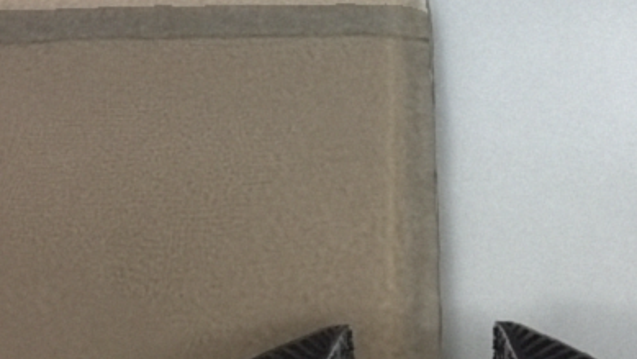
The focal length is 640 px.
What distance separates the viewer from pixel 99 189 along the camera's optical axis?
0.23 metres

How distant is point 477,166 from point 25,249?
14.9cm

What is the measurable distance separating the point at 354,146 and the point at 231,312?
0.221ft

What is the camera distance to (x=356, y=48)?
24.2cm

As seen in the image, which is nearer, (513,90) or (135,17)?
(513,90)

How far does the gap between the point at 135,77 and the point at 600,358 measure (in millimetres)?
189

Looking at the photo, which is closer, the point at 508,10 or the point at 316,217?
the point at 316,217

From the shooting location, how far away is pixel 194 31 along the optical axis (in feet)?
0.84

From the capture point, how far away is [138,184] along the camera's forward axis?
0.23 metres

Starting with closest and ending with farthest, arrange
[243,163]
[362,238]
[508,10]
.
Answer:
[362,238] < [243,163] < [508,10]

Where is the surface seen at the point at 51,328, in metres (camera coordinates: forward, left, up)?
(0.209, 0.077, -0.044)

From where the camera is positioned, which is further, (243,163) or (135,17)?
(135,17)

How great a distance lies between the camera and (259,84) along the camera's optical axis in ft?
0.80

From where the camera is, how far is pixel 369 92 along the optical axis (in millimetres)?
232

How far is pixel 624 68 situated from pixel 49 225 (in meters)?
0.21

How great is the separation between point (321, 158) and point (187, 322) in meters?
0.07

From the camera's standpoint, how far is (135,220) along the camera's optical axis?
0.22 meters

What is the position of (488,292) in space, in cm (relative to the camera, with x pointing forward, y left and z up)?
(19.9, -5.4, -3.6)

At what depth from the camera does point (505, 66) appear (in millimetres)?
241

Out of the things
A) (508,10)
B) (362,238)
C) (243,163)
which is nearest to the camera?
(362,238)

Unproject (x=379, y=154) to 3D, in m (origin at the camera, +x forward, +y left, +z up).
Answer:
(0.220, -0.021, 0.008)

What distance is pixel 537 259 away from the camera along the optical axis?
0.661ft

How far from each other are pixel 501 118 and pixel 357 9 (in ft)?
0.23
